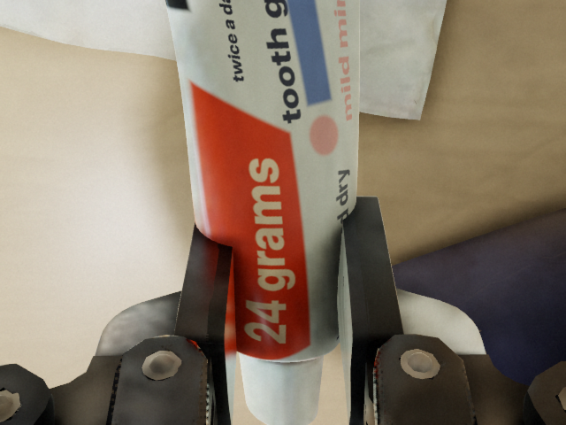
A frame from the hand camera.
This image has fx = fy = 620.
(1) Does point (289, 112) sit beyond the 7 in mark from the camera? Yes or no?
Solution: No.
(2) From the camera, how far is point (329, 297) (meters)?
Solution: Roughly 0.112 m.
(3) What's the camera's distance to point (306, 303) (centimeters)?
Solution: Roughly 10.9 cm.
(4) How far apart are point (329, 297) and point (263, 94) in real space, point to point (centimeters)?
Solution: Roughly 3.8 cm.
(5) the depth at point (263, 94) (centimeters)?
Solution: Roughly 10.2 cm.
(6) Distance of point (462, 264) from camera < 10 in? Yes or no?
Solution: Yes.
